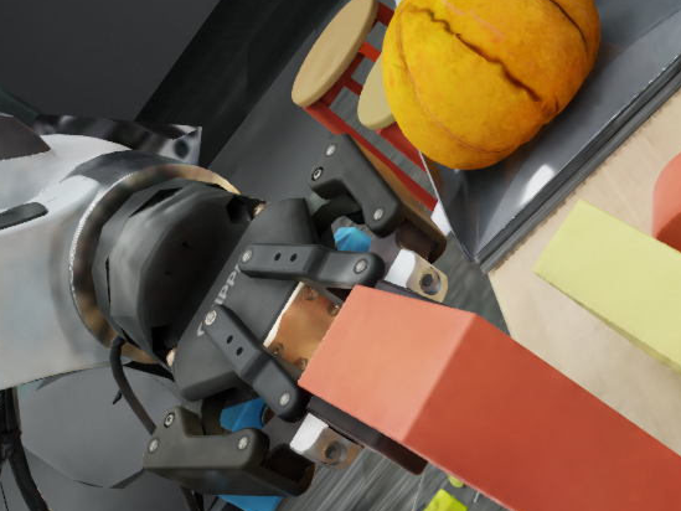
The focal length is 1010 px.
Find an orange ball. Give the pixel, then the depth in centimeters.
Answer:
(444, 70), 57.1 centimeters

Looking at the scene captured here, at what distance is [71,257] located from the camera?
1.325ft

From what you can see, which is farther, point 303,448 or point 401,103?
point 401,103

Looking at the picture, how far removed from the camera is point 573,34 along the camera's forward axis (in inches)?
22.56

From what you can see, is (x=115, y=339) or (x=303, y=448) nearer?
(x=303, y=448)

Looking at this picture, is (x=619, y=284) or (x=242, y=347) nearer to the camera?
(x=242, y=347)

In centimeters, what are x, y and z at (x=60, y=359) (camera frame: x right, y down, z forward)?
(-11.3, 4.2, 40.9)

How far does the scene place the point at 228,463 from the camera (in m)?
0.311

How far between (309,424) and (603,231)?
0.164 m

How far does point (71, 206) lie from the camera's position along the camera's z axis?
40.1 cm

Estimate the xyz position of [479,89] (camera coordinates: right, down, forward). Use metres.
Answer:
(0.078, -0.093, 0.568)

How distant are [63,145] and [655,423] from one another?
0.297 metres

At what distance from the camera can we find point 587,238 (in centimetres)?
40.5

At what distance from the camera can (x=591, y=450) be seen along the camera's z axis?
0.849ft

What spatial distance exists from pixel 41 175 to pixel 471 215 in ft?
0.956

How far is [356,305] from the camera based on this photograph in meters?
0.303

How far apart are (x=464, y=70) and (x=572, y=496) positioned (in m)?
0.351

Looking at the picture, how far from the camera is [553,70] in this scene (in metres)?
0.566
